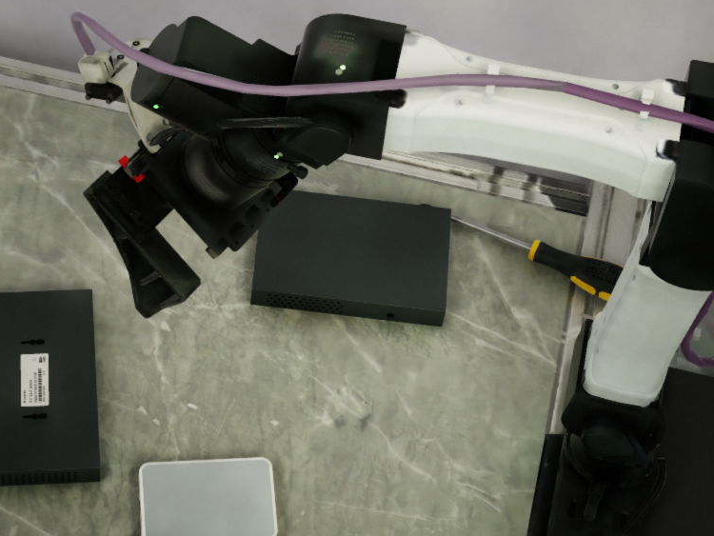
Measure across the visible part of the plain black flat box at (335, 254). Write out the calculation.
True size ≈ 15.9 cm
Endpoints: (256, 245), (448, 268)
Size in pixels = √((448 - 256)² + (268 - 245)²) = 193 px
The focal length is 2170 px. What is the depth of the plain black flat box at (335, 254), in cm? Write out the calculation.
Distance = focal length · true size / size in pixels = 2170 · 15.9 / 193 = 178.8 cm
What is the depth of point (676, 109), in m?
1.33
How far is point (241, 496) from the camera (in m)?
1.67
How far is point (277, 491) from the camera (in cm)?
170.0
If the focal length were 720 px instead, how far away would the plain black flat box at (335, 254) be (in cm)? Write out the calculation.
Distance = focal length · true size / size in pixels = 720 · 15.9 / 193 = 59.3 cm
